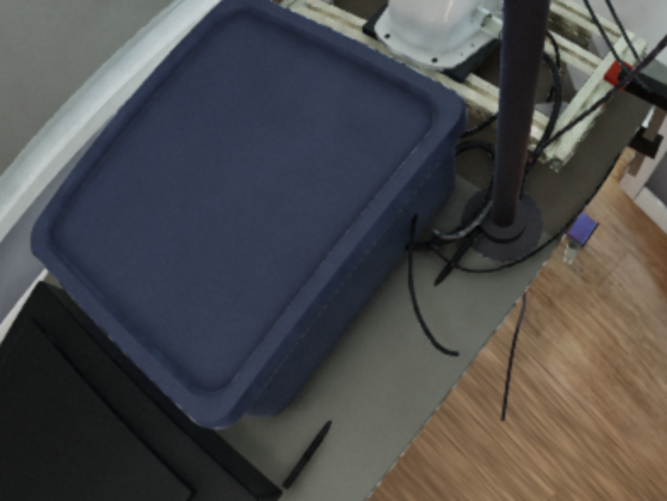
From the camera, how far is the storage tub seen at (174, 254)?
594 mm.

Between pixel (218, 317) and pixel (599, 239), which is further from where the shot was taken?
Pixel (599, 239).

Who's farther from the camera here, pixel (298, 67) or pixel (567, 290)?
Pixel (567, 290).

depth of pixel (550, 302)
1341 mm.

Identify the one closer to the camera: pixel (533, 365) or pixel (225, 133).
Pixel (225, 133).

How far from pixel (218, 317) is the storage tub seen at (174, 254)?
93 mm.

